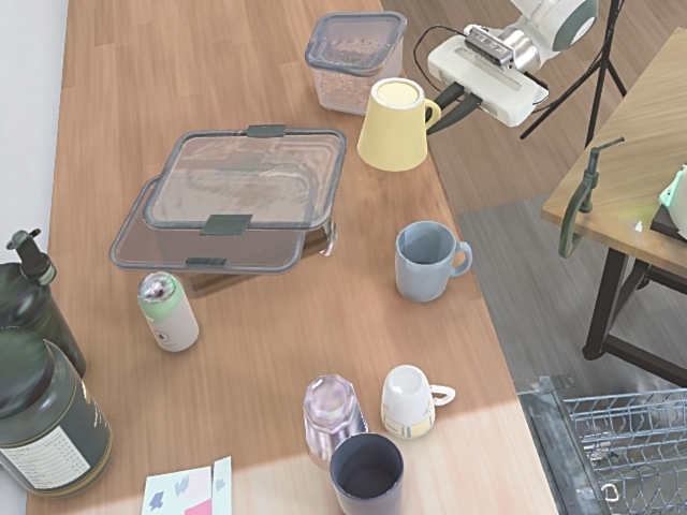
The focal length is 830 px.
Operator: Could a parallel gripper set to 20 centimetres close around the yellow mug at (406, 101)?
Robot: yes
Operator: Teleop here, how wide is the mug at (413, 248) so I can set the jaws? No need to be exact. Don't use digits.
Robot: twelve centimetres
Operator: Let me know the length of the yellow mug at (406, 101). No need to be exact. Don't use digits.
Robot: fourteen centimetres
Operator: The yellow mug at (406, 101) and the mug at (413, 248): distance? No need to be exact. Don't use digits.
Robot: twenty-two centimetres
